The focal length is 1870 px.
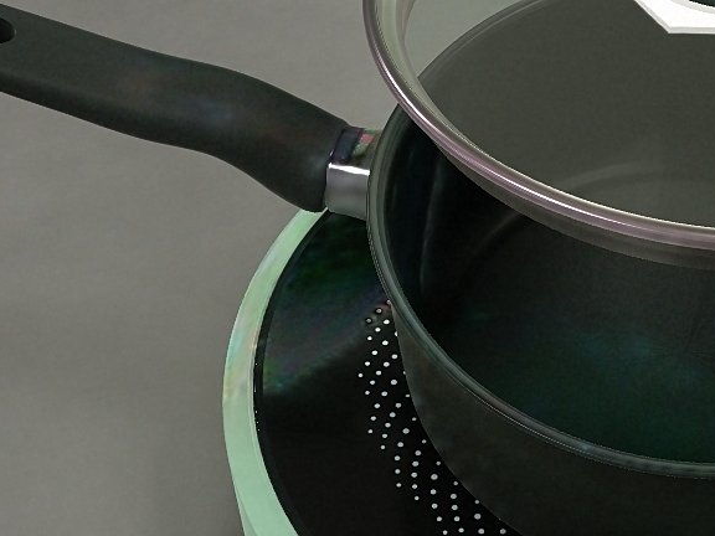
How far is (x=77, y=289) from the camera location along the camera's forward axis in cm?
74.4

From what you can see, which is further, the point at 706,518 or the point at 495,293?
the point at 495,293

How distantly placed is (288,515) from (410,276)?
8.7 centimetres

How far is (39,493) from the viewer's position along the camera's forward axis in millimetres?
685

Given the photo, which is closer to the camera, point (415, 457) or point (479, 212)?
point (415, 457)

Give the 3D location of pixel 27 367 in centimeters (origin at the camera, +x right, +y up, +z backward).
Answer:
(-12.7, -3.9, -72.2)

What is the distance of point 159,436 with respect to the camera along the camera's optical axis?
69.6cm

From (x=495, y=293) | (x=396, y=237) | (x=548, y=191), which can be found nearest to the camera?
(x=548, y=191)

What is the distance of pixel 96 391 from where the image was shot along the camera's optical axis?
712mm

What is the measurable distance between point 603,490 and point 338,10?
0.379 m

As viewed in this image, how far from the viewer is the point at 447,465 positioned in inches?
22.71

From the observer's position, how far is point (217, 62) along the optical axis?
82.0cm

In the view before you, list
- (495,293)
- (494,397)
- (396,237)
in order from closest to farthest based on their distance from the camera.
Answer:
(494,397)
(396,237)
(495,293)

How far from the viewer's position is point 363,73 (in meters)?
0.809

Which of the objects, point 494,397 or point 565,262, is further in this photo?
point 565,262

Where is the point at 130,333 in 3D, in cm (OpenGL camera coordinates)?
(-8.8, -2.5, -72.8)

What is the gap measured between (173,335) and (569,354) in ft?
0.592

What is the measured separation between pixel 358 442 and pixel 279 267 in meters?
0.080

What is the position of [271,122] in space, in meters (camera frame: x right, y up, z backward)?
(-0.027, 0.045, -0.576)

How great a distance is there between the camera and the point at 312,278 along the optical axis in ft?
2.118

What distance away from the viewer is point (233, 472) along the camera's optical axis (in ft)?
1.980

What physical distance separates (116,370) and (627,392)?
21.3 cm

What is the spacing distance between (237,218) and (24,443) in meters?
0.130
